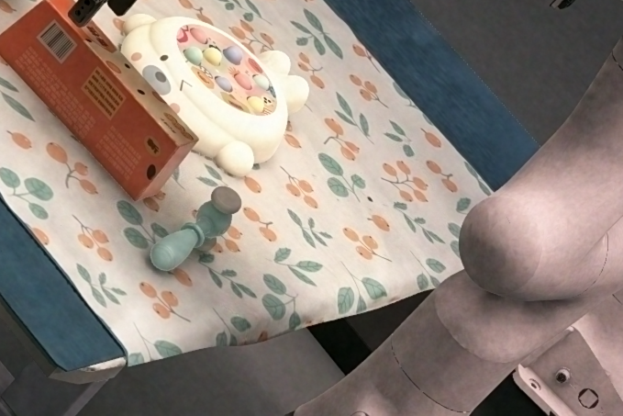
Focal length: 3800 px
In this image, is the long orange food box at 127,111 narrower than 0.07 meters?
no
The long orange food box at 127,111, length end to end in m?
approx. 0.23 meters
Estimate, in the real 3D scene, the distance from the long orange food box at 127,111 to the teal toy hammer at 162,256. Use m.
approx. 0.17 meters
